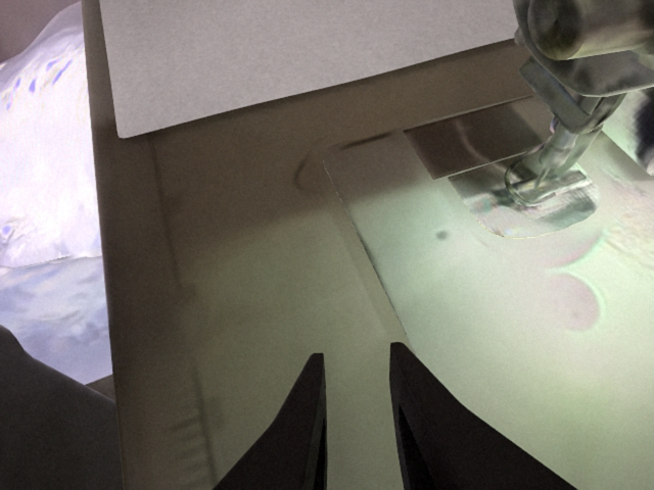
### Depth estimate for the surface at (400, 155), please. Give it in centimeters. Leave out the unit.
22.4

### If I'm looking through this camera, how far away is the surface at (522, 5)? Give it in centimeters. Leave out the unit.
13.0

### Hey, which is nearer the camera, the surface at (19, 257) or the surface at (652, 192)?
surface at (652, 192)

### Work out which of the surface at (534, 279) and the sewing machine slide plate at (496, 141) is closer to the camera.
surface at (534, 279)

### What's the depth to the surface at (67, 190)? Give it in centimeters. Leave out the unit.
94.5

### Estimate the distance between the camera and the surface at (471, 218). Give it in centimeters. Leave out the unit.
20.1

